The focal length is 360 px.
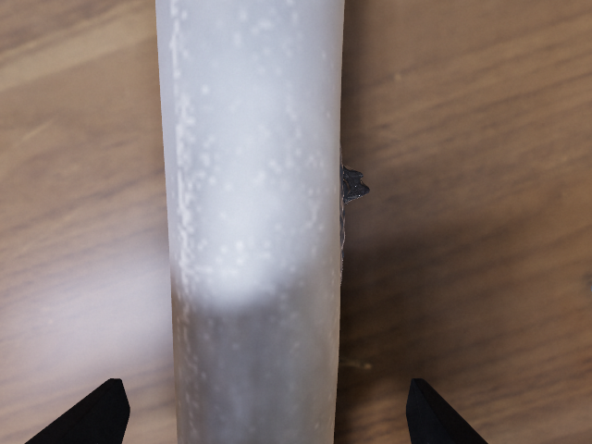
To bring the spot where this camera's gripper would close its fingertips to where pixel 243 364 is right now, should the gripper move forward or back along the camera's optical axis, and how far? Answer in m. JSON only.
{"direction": "back", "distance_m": 0.022}

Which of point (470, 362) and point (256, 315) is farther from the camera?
point (470, 362)

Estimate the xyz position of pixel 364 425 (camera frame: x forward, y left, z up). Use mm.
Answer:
(133, -25, -75)

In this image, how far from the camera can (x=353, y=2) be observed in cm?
11.0

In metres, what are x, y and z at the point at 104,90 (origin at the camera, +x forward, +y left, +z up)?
(0.113, 0.060, 0.041)

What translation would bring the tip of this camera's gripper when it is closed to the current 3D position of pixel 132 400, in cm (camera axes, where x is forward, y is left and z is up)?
(3.0, 5.1, -1.7)

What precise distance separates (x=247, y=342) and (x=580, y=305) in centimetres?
12.0

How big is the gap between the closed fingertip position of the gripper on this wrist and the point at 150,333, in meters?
0.05

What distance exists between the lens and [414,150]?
11.7cm

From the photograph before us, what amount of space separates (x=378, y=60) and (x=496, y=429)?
138 millimetres

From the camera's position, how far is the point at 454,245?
12.3 cm

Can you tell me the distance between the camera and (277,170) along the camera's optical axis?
0.07m

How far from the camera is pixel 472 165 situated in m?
0.12

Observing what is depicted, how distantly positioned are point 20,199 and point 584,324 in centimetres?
19.7

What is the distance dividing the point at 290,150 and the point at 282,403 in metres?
0.06

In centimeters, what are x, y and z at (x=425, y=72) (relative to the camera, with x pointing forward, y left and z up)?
(11.3, -4.1, 4.7)

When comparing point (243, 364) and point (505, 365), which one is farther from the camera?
point (505, 365)

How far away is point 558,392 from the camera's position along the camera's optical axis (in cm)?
13.2

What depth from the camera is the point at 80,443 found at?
79 mm

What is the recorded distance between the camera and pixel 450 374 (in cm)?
13.0

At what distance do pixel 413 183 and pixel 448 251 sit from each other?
0.03 meters

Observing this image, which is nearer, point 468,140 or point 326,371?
point 326,371

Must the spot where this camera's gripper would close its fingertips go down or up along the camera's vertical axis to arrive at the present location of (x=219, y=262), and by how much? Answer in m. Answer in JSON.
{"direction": "up", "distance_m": 0.039}

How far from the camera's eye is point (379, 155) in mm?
117

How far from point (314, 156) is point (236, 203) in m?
0.02
